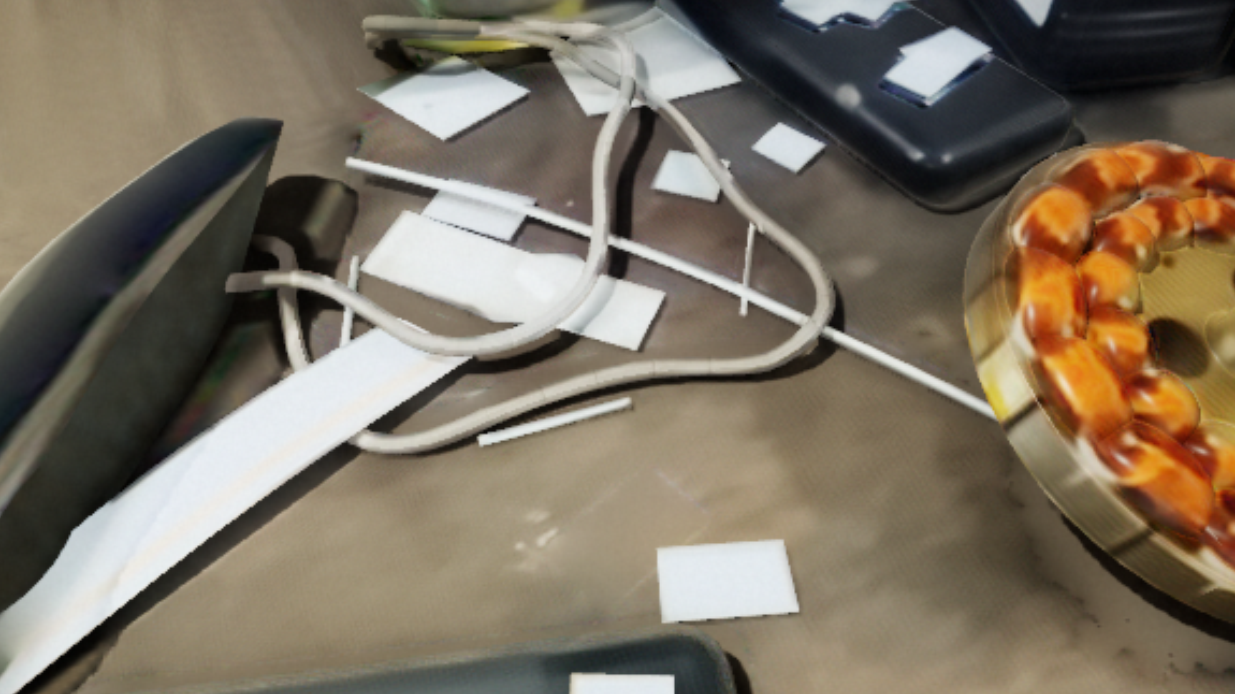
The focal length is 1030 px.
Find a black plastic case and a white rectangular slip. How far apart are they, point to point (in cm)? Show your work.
Black plastic case: pixel (991, 114), depth ≈ 32.4 cm
White rectangular slip: pixel (684, 568), depth ≈ 23.6 cm
Gap across the image ≈ 16.1 cm
Depth gap = 32.4 - 23.6 = 8.8 cm
Straight-line distance = √(gap across the image² + depth gap²) = √(16.1² + 8.8²) = 18.3 cm
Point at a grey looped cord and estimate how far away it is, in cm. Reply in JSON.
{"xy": [465, 428], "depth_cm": 25.8}
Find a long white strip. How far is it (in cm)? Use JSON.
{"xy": [160, 538], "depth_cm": 23.3}
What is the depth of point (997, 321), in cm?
22.8
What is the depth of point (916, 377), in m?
0.27
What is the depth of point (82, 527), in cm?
23.3
